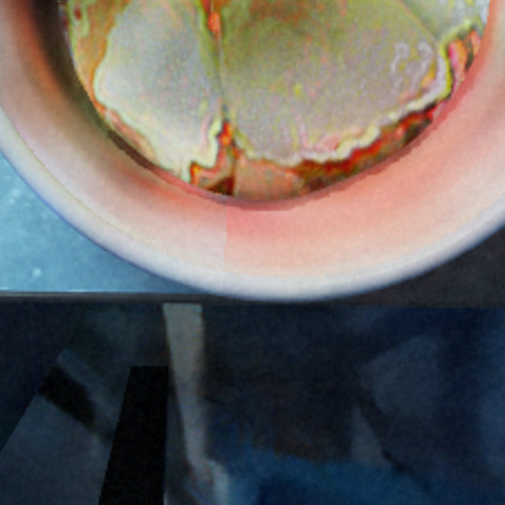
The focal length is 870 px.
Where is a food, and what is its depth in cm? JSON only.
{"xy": [160, 39], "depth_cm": 23.3}
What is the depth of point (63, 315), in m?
0.909
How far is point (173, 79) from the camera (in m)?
0.235
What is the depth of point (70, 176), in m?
0.219
